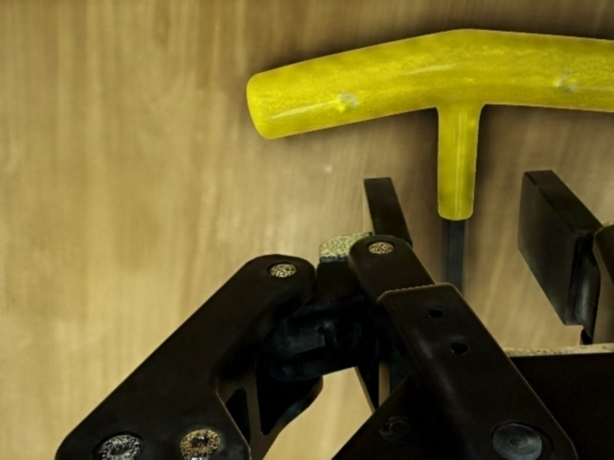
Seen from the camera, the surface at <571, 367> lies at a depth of 9.8 centimeters.
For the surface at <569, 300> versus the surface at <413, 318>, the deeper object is the surface at <569, 300>.
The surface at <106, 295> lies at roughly 20.8 centimeters from the camera.
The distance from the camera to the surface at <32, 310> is 21.0 centimeters.
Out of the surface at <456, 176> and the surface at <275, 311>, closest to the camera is the surface at <275, 311>.
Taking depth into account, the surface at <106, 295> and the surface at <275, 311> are 11.0 centimeters apart.
